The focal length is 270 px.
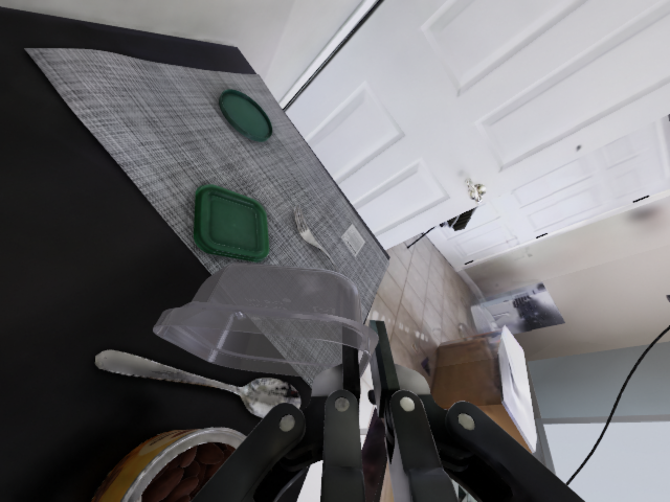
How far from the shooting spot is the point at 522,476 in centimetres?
7.6

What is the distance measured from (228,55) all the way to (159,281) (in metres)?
0.422

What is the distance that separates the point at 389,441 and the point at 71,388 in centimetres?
20.6

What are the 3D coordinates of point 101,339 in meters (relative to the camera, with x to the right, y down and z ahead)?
(-0.169, 0.064, 0.193)

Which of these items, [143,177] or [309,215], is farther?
[309,215]

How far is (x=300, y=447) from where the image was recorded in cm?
8.8

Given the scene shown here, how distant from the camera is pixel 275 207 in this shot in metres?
0.382

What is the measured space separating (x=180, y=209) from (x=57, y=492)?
0.720ft

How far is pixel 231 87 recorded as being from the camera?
423 millimetres

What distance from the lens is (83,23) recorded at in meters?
0.283

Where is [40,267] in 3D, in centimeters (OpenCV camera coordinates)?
(-20.5, 1.1, 18.5)

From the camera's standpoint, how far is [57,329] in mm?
179

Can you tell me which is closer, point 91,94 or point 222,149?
point 91,94

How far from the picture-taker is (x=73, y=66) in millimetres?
252

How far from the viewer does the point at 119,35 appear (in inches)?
12.25

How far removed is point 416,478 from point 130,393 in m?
0.212

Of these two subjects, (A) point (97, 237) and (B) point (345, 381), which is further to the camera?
(A) point (97, 237)
